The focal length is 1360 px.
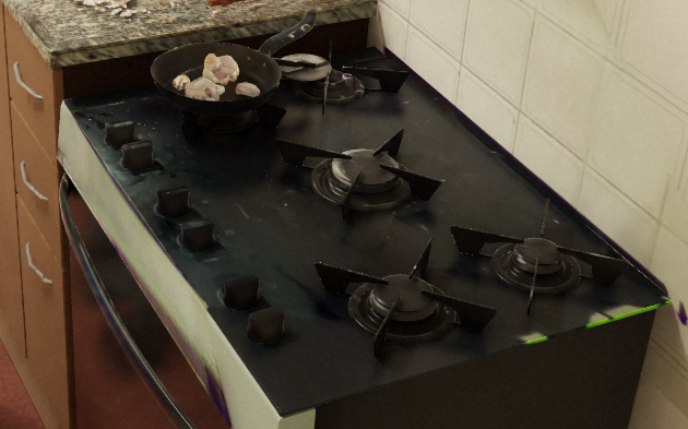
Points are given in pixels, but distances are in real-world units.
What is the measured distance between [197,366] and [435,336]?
28.6 cm

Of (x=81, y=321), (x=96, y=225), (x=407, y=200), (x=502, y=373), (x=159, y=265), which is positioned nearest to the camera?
(x=502, y=373)

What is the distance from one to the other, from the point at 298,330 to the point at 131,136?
18.14 inches

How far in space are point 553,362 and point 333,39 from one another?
2.490 ft

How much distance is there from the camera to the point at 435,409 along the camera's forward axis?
61.07 inches

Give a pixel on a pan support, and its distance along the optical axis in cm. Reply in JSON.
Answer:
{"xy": [602, 265], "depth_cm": 165.1}

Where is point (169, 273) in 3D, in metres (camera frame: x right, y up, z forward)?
(-0.211, -0.071, 1.653)

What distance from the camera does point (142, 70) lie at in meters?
2.021

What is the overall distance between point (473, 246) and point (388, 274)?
118mm

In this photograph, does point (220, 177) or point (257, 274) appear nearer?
point (257, 274)

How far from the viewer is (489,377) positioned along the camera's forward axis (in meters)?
1.568

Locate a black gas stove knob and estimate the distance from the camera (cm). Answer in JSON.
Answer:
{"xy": [178, 207], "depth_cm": 171.6}

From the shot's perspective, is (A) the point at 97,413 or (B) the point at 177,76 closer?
(B) the point at 177,76

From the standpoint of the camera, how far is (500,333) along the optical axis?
1.565 m

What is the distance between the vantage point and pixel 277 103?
6.538 feet

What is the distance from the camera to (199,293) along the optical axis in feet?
5.214

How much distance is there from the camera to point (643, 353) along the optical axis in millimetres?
1691

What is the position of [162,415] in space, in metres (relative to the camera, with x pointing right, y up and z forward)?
(-0.243, -0.268, 1.824)

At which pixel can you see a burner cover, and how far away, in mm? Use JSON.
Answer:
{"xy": [540, 243], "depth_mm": 1674}

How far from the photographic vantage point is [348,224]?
1.734 metres
